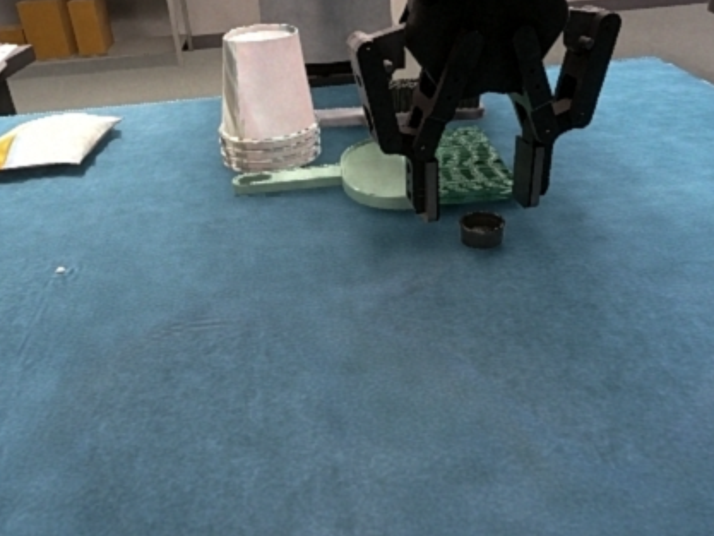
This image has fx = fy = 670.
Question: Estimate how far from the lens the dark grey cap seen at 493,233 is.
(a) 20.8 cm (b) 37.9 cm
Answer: (b)

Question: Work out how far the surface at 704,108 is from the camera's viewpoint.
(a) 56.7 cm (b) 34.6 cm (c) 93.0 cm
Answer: (a)

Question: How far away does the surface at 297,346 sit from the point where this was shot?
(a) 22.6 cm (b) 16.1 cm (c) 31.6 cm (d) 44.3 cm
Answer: (c)

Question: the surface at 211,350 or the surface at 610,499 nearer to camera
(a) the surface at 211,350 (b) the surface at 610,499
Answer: (b)

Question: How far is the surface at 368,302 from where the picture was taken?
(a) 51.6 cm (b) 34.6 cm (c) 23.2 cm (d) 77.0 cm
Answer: (b)

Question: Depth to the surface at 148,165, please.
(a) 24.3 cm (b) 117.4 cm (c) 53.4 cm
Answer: (c)

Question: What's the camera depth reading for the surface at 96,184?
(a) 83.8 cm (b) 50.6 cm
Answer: (b)

